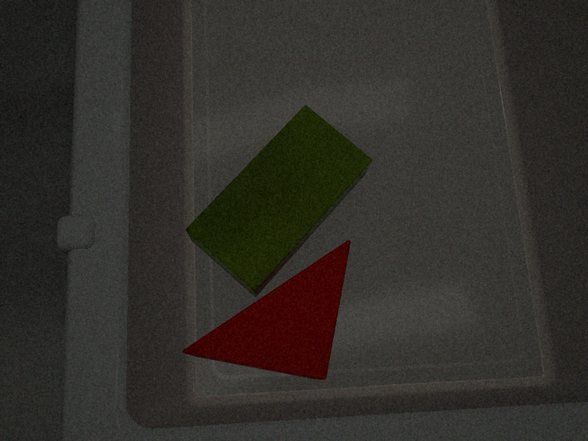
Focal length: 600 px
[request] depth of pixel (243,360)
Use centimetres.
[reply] 14.3 cm.
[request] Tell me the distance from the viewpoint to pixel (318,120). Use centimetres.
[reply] 17.3 cm.
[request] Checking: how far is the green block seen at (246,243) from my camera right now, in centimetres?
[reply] 16.3 cm.
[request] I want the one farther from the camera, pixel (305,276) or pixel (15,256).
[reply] Pixel (15,256).
